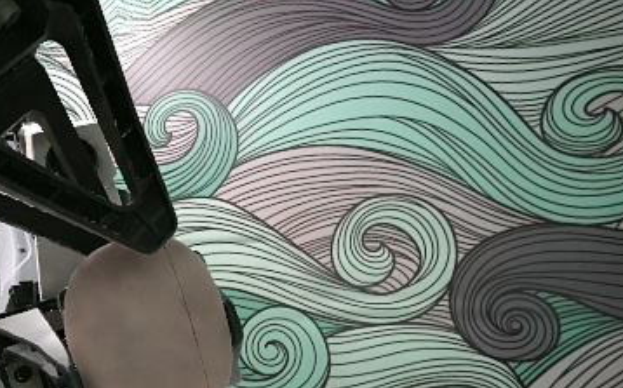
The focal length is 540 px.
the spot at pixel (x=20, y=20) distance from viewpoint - 13 centimetres.
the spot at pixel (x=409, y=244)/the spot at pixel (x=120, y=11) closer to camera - The spot at pixel (x=409, y=244).
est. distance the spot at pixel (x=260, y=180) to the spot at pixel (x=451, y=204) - 27 centimetres.
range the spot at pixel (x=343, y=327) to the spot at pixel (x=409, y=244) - 15 centimetres.
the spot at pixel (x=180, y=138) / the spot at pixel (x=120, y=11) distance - 26 centimetres.
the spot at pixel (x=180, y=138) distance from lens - 86 centimetres.
